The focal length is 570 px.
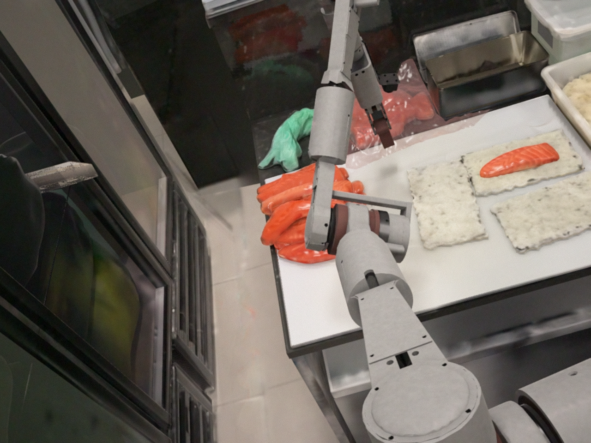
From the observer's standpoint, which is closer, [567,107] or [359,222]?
[359,222]

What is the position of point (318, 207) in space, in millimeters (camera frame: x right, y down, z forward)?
(30, -18, 745)

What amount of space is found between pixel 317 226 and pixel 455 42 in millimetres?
716

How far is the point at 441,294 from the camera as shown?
0.930 metres

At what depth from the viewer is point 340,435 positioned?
1245mm

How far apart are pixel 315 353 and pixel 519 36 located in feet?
2.525

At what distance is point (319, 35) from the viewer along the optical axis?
47.59 inches

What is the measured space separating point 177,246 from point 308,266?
1029mm

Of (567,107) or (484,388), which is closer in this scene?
(567,107)

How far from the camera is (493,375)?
111.5 centimetres

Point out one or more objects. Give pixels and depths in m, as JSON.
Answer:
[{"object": "rectangular metal container", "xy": [456, 99], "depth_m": 1.149}, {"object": "green cloth", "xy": [285, 147], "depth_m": 1.203}, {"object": "white rice tray", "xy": [555, 74], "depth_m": 1.105}, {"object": "rice covered sheet", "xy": [530, 224], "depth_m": 0.961}, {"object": "salmon fillet", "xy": [292, 195], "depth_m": 1.079}]

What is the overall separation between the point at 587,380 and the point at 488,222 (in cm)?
60.5

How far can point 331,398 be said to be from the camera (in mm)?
1187

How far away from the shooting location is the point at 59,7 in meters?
1.594

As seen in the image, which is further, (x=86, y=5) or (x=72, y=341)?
(x=86, y=5)

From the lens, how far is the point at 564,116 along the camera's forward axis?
1102mm

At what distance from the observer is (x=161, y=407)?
4.917 ft

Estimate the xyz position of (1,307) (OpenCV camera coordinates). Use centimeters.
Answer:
(-50.5, 14.7, 98.6)
